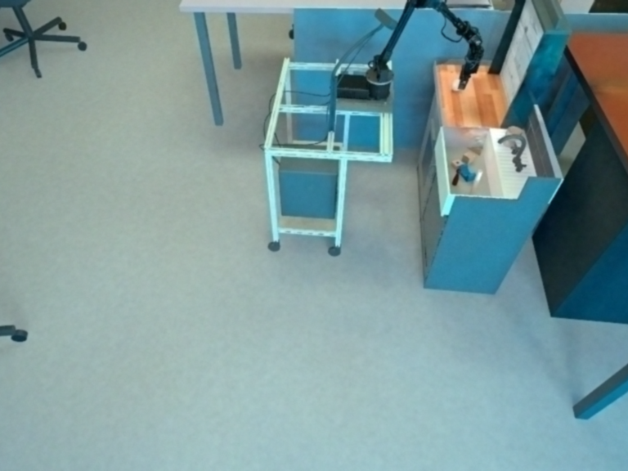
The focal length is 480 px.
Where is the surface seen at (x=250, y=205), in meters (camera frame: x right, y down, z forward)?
(-0.302, -0.141, 2.233)

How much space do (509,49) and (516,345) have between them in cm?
110.8

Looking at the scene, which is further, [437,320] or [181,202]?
[181,202]

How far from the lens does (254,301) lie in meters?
1.912

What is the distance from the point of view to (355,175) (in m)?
2.360

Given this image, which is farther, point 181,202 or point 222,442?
point 181,202

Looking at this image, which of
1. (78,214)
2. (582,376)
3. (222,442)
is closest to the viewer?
(222,442)

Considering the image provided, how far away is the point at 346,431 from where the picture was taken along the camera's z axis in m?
1.607

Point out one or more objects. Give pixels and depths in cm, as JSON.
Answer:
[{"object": "sink cabinet", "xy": [432, 228], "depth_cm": 185.9}]

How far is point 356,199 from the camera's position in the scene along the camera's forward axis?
7.420ft

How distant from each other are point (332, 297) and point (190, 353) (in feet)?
1.954

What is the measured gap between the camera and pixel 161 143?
8.229 feet

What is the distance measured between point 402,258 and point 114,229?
1.305 m

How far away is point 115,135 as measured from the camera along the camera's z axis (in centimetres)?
255.1

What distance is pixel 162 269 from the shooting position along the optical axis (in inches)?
78.83

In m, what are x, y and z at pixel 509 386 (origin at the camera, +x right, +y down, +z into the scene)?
(0.675, 0.526, 1.716)

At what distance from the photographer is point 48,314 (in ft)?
6.100

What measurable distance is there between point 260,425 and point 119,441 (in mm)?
480
